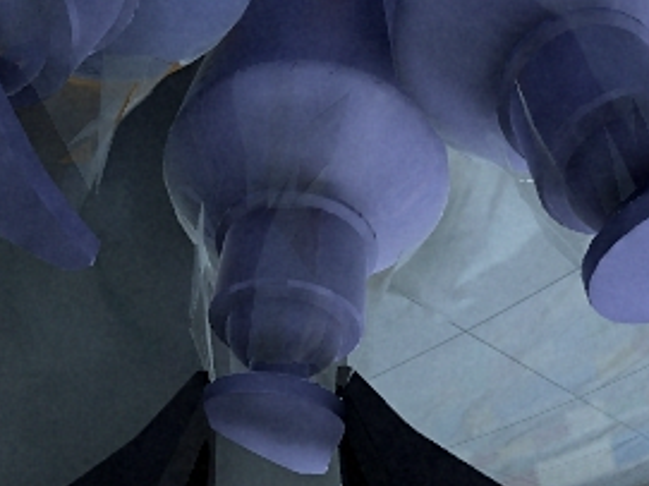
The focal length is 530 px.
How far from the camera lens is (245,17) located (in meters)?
0.147

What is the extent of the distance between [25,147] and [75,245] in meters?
0.018

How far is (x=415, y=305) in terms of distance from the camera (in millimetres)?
1509

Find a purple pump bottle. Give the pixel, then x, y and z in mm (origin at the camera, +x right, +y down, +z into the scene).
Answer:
[276,266], at (-9, 5, 102)

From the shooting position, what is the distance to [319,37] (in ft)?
0.413

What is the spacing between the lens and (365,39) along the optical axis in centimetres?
13.1

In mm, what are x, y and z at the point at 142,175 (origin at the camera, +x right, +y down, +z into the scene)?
(-64, -24, 179)

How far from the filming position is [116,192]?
0.167 metres

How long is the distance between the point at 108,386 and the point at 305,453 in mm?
59

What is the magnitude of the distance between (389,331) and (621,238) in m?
1.587

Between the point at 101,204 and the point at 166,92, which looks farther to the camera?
the point at 166,92

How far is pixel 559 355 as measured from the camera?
1.705m

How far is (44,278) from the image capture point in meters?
0.135

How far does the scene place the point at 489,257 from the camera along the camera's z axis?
1338 mm

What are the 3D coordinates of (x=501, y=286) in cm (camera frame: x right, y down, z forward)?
(49.8, 12.0, 142.6)

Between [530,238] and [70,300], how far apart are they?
1286mm
